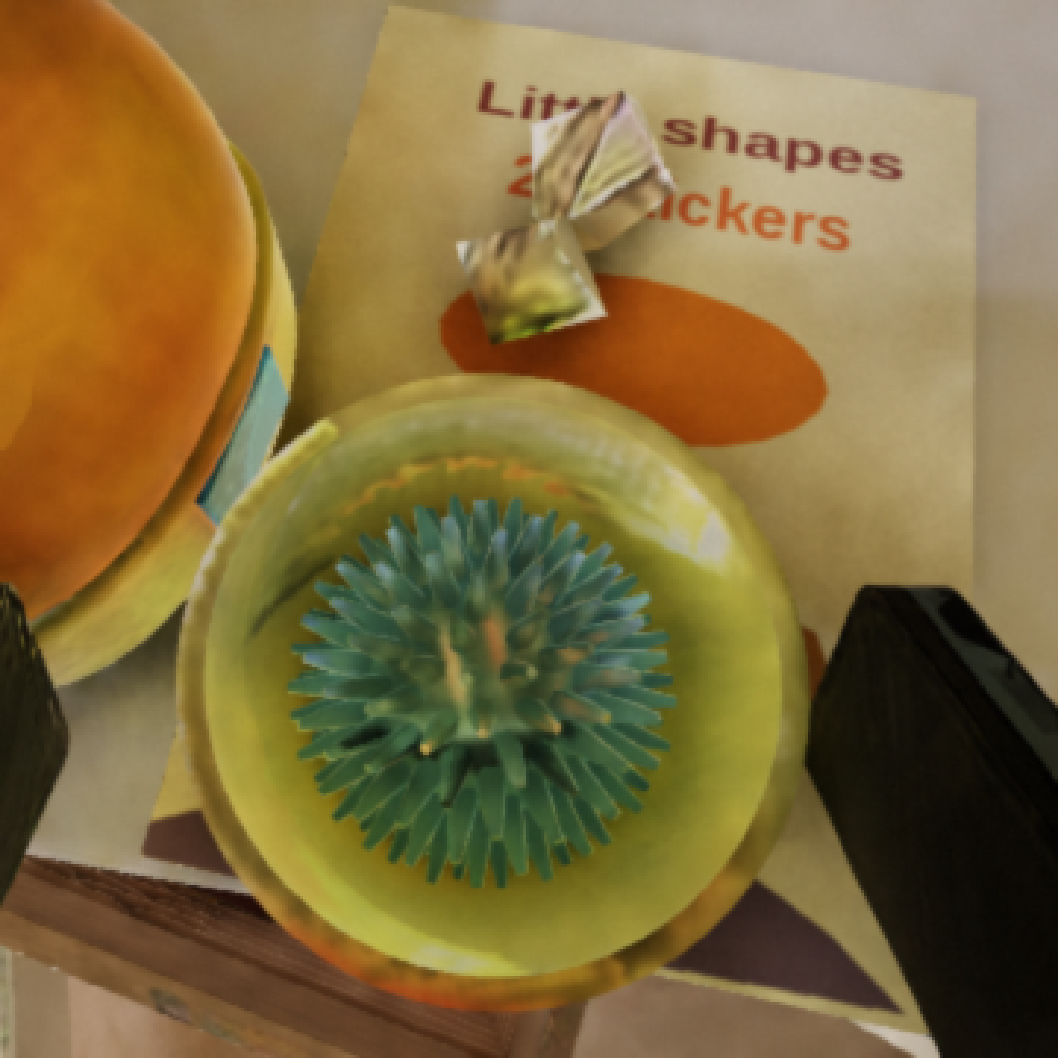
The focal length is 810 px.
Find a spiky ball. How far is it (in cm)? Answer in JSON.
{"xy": [501, 745], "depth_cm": 8.3}
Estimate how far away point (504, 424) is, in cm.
8.9
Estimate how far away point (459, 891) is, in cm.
9.2
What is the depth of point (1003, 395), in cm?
12.4
